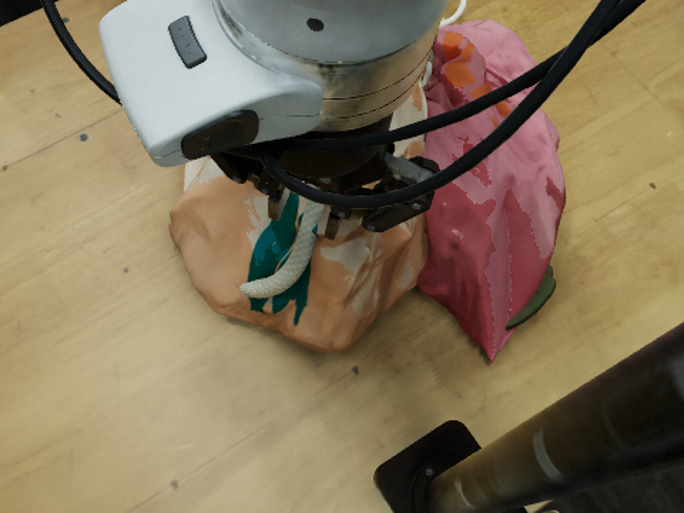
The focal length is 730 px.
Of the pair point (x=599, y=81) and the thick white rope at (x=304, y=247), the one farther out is point (x=599, y=81).
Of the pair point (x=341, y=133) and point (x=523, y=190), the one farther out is point (x=523, y=190).
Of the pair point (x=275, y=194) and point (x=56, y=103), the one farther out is point (x=56, y=103).
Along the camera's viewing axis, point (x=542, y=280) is 0.56 meters out.
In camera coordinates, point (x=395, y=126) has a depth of 0.51 meters.
